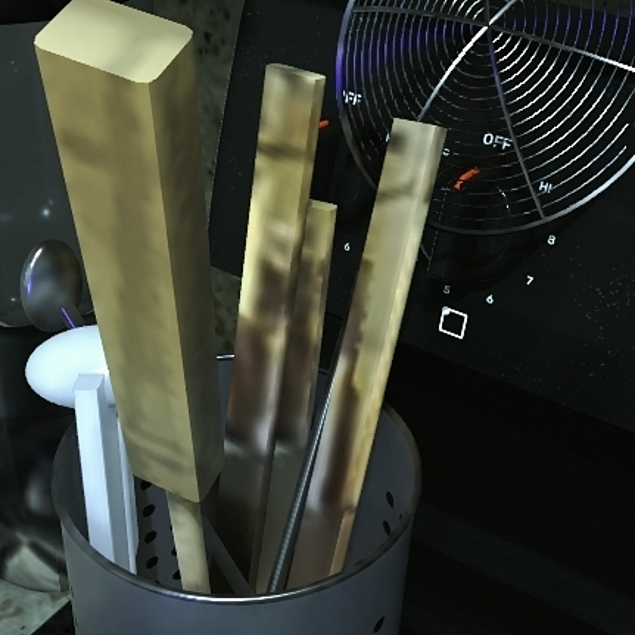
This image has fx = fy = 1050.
Is the long wooden utensil at (x=168, y=411) in excess of 0.33 m from the lens? Write 1 for yes and 0 for no.
=> 0
How far is the wire strainer at (x=345, y=25) to the steel spoon at (x=53, y=304)?
=> They're about 0.134 m apart.
How far away from the viewer does the wire strainer at (x=345, y=25) sit?
=> 0.342 m or so.
Which of these is closer to the viewer: the surface at (x=274, y=226) or the surface at (x=9, y=547)?
=> It looks like the surface at (x=274, y=226) is nearer.
Could you estimate how far the steel spoon at (x=53, y=304) is from the camera?
=> About 0.356 m from the camera.
Depth of the surface at (x=168, y=243) from the viewer?
=> Looks like 0.175 m.
distance from camera to the surface at (x=366, y=112)?
=> Somewhere near 0.466 m.
